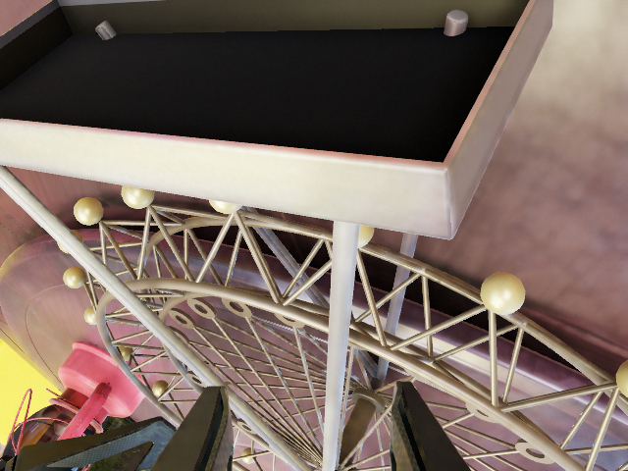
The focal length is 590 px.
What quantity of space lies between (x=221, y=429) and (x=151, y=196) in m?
0.161

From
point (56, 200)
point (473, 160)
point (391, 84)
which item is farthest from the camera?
point (56, 200)

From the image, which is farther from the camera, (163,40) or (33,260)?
(33,260)

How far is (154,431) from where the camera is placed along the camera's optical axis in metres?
0.308

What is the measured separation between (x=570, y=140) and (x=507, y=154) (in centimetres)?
2.9

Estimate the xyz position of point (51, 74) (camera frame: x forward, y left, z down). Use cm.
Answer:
(24.4, 10.9, -6.7)

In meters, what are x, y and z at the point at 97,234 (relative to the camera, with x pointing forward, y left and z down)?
(0.469, 0.173, -0.001)

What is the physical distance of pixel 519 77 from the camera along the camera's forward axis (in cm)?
14.4

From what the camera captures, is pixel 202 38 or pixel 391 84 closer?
pixel 391 84

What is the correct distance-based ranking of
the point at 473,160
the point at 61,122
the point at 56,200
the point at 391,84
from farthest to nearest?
the point at 56,200, the point at 61,122, the point at 391,84, the point at 473,160

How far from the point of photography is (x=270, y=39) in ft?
0.689

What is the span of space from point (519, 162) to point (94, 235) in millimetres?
336

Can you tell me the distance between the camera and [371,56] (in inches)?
7.16

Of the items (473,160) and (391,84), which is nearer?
(473,160)

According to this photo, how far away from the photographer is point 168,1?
0.230 m

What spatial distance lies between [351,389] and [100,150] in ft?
0.853

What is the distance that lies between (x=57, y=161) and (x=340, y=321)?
9.9 centimetres

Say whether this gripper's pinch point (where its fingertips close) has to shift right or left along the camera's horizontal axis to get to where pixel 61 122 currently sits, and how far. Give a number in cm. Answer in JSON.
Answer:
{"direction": "left", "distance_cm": 9.0}

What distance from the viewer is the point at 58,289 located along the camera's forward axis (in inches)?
22.89

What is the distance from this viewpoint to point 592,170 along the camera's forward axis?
0.840 ft

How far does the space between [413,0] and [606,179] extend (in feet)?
0.430

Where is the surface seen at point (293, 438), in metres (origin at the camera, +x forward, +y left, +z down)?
(0.352, 0.012, 0.121)

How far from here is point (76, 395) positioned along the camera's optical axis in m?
0.664

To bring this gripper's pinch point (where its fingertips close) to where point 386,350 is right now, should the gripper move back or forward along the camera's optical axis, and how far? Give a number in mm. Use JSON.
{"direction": "forward", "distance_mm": 82}

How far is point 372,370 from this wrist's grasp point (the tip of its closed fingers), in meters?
0.252

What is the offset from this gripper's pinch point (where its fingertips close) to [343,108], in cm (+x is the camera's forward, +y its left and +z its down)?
(3.7, -0.8, -7.4)

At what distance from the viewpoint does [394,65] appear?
0.572 ft
